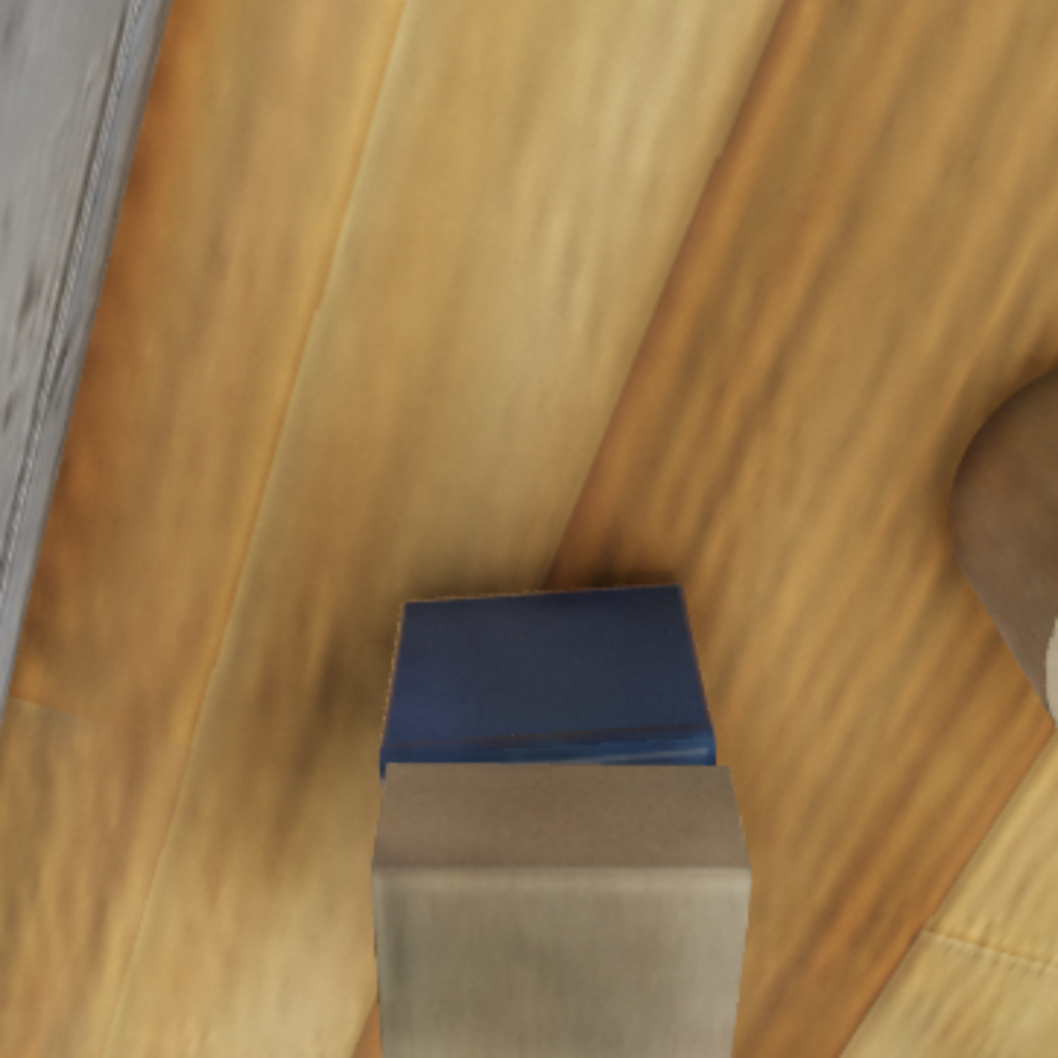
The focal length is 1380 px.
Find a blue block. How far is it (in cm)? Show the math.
Pixel: (518, 697)
Edge pixels: (388, 692), (701, 673)
Apparent span = √((701 - 388)² + (692 - 673)²) = 314 px
True span ≈ 2.8 cm
Depth = focal length × true span / apparent span = 1380 × 2.8 / 314 = 12.3 cm
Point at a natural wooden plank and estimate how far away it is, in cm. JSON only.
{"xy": [600, 884], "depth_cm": 10.4}
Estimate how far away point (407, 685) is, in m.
0.13
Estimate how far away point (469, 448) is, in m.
0.13
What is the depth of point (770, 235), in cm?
12.4
